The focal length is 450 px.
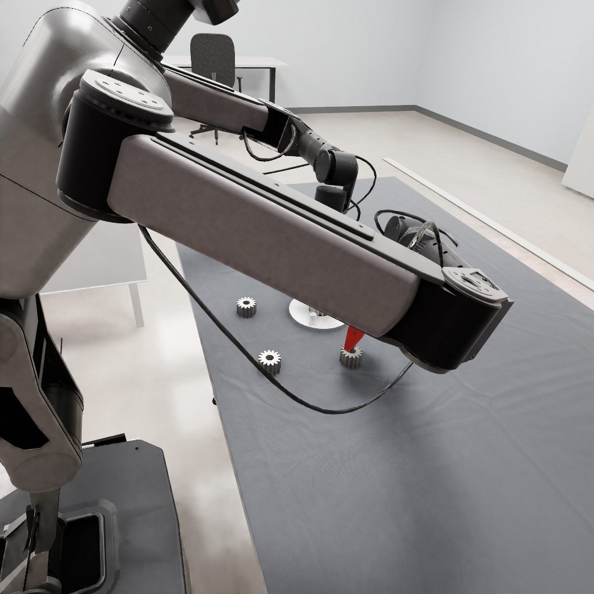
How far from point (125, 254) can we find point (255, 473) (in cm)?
147.4

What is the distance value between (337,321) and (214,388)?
0.305 m

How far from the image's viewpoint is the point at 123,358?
215.4 centimetres

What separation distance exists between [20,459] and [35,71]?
0.653 metres

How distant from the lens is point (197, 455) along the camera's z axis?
1729 mm

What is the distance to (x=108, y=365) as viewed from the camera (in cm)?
211.0

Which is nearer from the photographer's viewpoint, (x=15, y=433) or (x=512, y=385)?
(x=15, y=433)

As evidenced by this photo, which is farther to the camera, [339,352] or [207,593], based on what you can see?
[207,593]

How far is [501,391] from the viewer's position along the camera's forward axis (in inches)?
31.99

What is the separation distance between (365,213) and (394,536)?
3.448 feet

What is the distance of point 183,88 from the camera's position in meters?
0.852

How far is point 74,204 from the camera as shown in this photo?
1.320 feet

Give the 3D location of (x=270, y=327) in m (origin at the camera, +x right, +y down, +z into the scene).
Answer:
(-0.057, 0.064, 0.933)

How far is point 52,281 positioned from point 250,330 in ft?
4.296

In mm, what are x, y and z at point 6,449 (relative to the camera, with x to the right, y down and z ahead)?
(-501, 263, 766)

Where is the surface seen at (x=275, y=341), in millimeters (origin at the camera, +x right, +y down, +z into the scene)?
(-43, 89, 897)

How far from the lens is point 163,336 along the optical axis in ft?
7.548

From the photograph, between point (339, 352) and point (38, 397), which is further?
point (339, 352)

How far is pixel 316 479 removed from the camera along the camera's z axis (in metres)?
0.647

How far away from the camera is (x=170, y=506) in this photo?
48.27 inches

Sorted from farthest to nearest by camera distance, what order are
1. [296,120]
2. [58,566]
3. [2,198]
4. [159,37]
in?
[58,566]
[296,120]
[159,37]
[2,198]

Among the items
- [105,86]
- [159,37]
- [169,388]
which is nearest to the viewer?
[105,86]

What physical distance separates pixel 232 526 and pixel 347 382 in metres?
0.983
